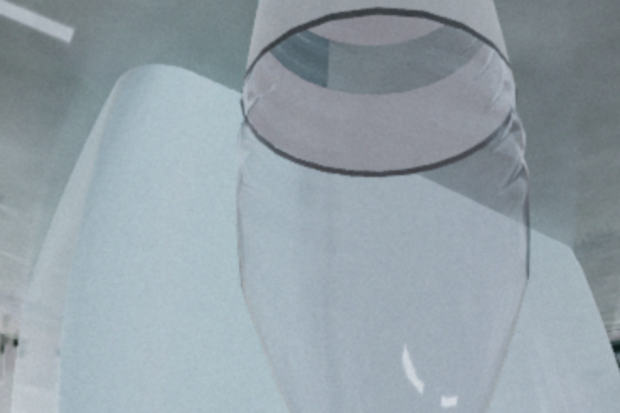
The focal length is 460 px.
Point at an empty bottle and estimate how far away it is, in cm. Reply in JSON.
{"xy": [391, 250], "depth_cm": 6.4}
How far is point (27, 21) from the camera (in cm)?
20.4
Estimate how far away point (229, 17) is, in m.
0.225
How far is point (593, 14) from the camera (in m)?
0.222
